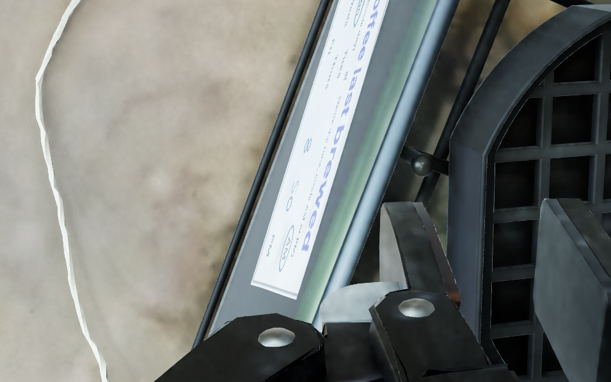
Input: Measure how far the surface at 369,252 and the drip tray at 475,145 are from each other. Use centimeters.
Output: 12.3 cm
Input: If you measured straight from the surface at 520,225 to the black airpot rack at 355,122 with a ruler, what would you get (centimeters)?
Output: 4.7 cm
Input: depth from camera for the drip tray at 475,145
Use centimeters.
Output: 21.6 cm
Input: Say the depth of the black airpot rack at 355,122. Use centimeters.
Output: 23.5 cm
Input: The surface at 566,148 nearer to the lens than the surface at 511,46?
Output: yes
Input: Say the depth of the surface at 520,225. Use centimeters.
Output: 23.7 cm
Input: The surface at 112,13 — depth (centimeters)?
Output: 29.9 cm
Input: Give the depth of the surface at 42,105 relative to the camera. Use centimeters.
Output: 30.0 cm
